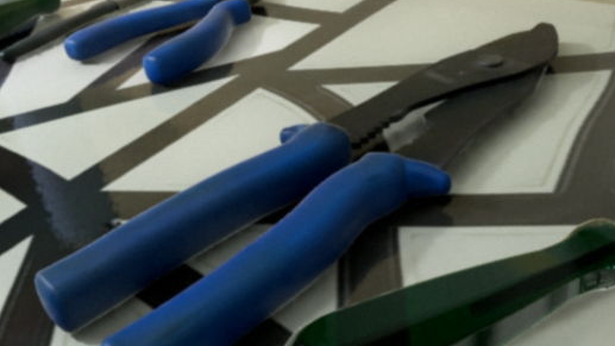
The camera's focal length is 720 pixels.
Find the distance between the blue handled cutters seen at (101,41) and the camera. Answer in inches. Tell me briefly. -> Around 15 inches.
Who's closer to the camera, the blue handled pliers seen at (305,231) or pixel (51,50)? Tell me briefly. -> The blue handled pliers seen at (305,231) is nearer.
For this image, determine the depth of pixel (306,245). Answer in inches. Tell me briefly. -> Its depth is about 8 inches.
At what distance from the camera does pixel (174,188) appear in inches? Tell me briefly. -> Roughly 10 inches from the viewpoint.
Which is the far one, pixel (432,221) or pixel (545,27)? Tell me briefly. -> Pixel (545,27) is further away.
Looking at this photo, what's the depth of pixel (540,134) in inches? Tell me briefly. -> Roughly 10 inches.
